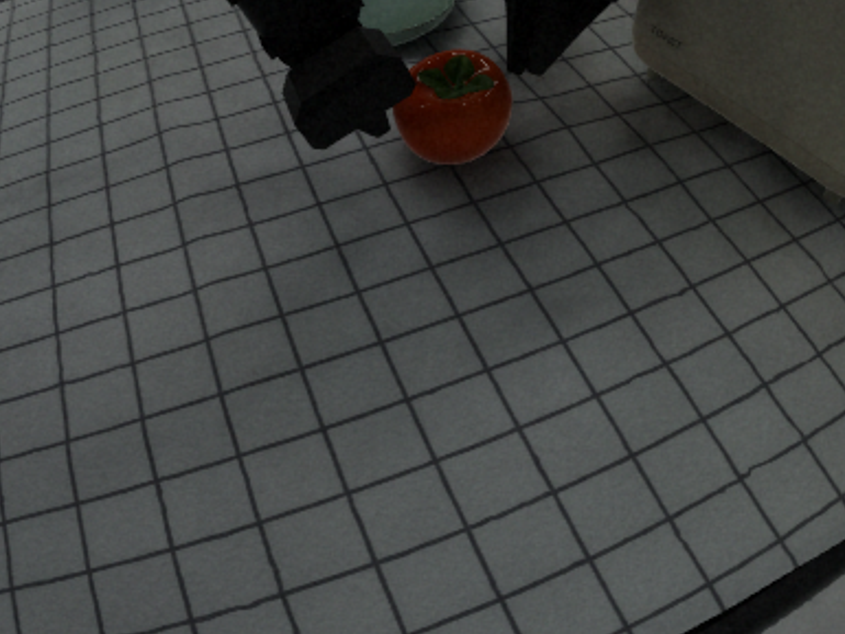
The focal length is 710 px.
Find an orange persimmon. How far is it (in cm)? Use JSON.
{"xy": [457, 104], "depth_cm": 44.5}
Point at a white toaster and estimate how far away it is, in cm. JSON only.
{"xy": [753, 47], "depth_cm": 43.0}
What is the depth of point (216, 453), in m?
0.355
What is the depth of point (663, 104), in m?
0.529
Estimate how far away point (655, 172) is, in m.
0.477
